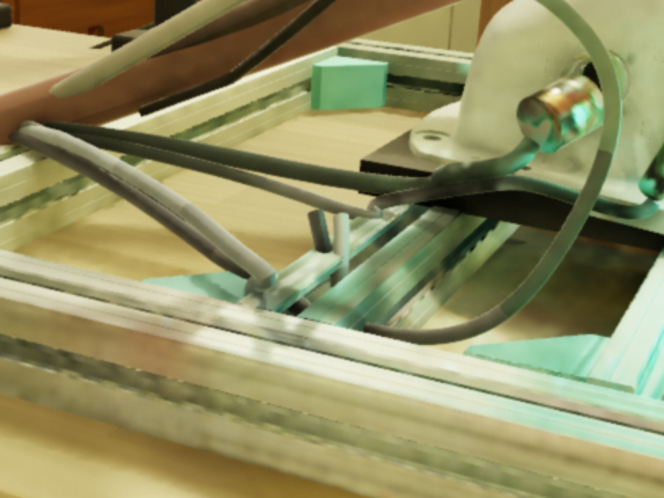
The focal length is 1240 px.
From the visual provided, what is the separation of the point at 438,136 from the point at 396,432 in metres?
0.233

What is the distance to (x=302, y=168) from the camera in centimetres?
51.9

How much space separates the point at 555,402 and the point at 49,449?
0.509ft

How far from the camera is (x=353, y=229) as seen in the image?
1.594ft

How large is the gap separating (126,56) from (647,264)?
0.254 meters

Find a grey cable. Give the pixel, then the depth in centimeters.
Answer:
(183, 206), 45.1 centimeters

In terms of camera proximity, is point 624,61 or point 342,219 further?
point 624,61

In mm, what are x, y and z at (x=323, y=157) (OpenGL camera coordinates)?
(-5, 52, -714)

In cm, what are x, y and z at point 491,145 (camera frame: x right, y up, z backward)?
(6.8, 4.4, -53.6)

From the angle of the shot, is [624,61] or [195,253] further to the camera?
[195,253]

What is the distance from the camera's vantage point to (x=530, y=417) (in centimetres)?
34.4

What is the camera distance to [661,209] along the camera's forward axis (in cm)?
47.6

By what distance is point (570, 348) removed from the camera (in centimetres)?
39.2

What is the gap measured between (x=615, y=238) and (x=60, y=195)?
25.7 cm

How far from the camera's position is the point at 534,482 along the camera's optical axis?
355mm

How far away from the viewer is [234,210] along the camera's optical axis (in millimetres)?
615

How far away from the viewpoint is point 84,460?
37.8 cm

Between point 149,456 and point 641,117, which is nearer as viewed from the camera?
point 149,456
